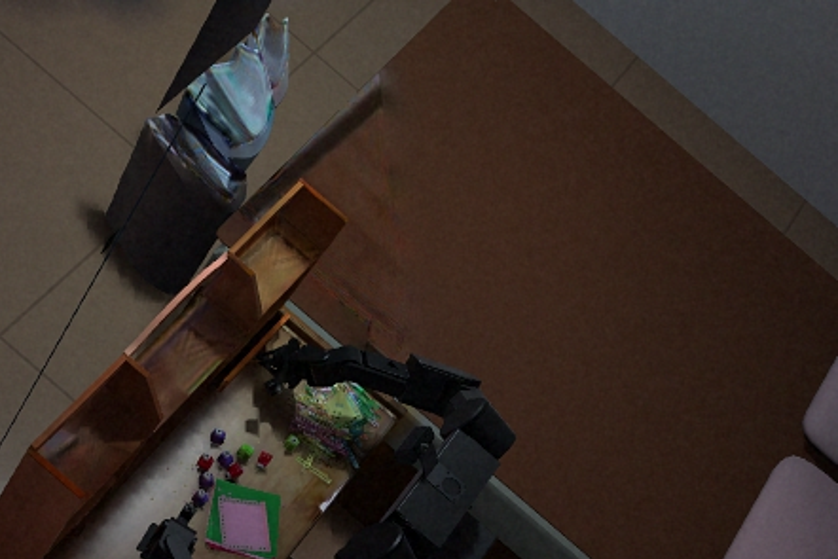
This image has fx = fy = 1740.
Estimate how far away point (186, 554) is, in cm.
330.6
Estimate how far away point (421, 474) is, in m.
3.350
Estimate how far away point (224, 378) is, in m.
3.827
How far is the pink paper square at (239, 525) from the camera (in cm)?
383.6
